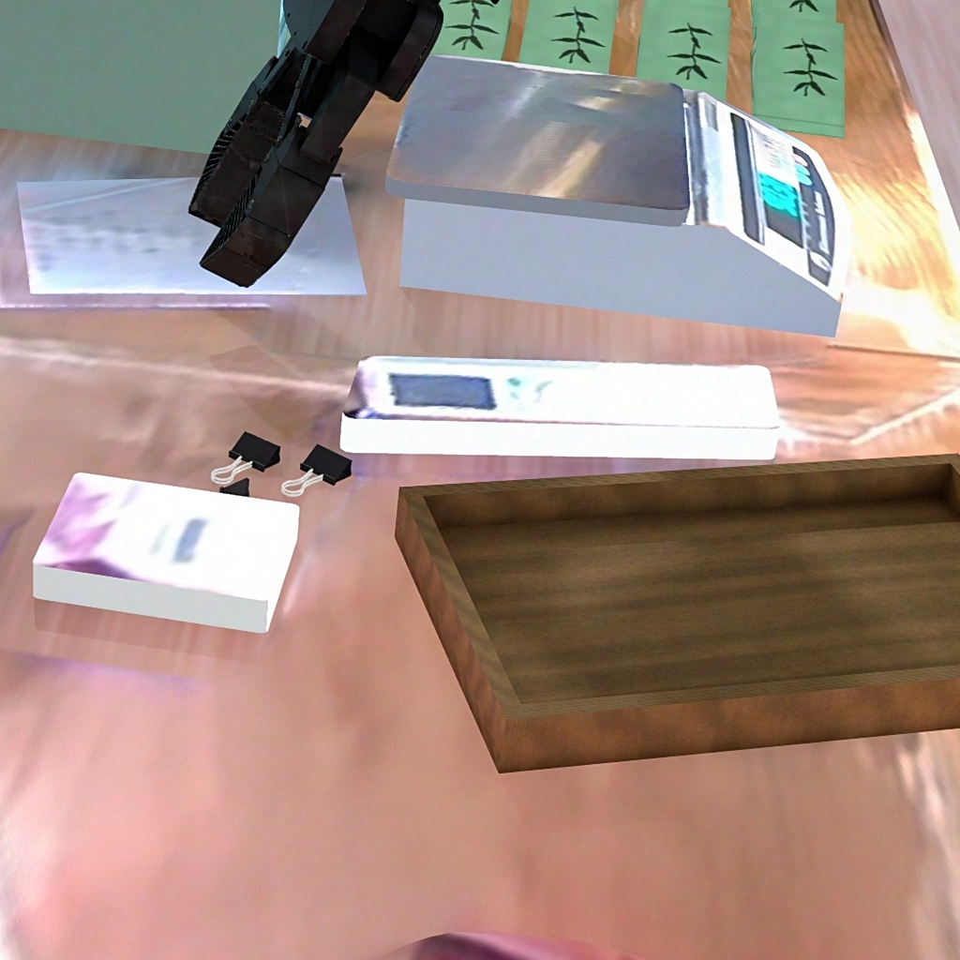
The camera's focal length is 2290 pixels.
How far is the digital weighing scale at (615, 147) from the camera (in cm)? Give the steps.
True size ~ 15.1 cm
Edge pixels: (400, 123), (686, 154)
Apparent size = sqrt((686 - 400)**2 + (154 - 123)**2) = 288 px
Distance = focal length * true size / apparent size = 2290 * 15.1 / 288 = 120.1 cm
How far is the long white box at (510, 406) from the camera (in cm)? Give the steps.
True size ~ 20.1 cm
Edge pixels: (346, 404), (777, 411)
Apparent size = sqrt((777 - 346)**2 + (411 - 404)**2) = 431 px
Distance = focal length * true size / apparent size = 2290 * 20.1 / 431 = 106.8 cm
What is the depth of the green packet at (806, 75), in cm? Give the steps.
True size ~ 6.0 cm
Edge pixels: (750, 75), (844, 75)
Apparent size = 844 - 750 = 94 px
Distance = focal length * true size / apparent size = 2290 * 6.0 / 94 = 146.2 cm
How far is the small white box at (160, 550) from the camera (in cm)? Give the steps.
True size ~ 9.7 cm
Edge pixels: (47, 533), (286, 570)
Apparent size = sqrt((286 - 47)**2 + (570 - 533)**2) = 242 px
Distance = focal length * true size / apparent size = 2290 * 9.7 / 242 = 91.8 cm
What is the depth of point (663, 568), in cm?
95.6
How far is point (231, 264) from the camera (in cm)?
109.1
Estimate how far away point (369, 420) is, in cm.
101.8
